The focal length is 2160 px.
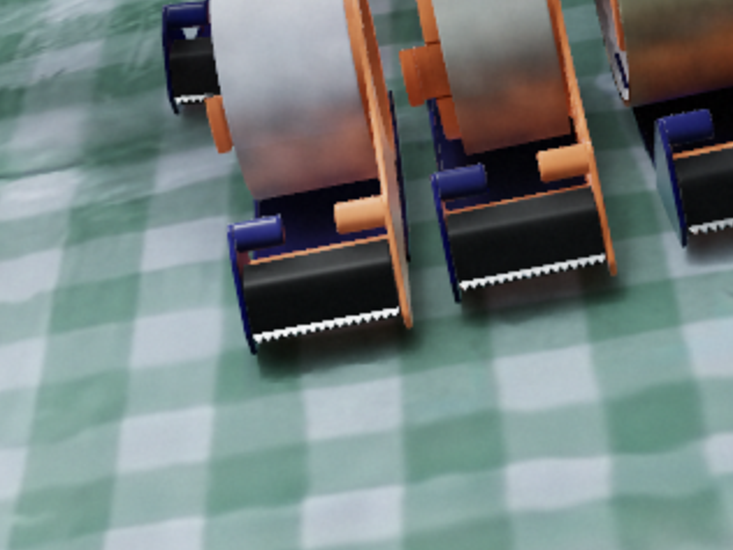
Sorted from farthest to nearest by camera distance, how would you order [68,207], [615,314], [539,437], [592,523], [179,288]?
[68,207]
[179,288]
[615,314]
[539,437]
[592,523]

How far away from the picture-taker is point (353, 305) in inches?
28.87

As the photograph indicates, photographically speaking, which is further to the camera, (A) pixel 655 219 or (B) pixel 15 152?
(B) pixel 15 152

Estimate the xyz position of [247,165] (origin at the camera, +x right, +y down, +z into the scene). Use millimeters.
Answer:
(-43, -40, 785)

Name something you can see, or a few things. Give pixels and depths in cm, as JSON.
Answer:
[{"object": "tan tape roll", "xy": [710, 24], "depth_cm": 77.3}, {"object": "white tape roll", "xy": [279, 100], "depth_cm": 77.2}, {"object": "tape dispenser", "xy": [328, 254], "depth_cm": 74.1}]

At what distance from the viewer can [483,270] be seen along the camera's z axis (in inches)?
28.90

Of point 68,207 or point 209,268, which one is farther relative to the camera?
point 68,207

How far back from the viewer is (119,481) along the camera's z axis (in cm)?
71.1

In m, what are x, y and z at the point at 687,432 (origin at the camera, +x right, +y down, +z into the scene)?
(0.100, 0.049, 0.671)

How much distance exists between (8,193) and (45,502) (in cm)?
20.4

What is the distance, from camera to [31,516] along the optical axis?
0.706 m

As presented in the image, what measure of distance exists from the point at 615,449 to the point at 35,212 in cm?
29.4

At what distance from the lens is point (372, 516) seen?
0.667 metres

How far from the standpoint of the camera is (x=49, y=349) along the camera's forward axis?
30.79 inches

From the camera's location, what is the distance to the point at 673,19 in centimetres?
77.1

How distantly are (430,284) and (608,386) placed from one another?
94 millimetres

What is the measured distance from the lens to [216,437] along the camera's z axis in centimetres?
72.0

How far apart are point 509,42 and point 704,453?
18.2cm
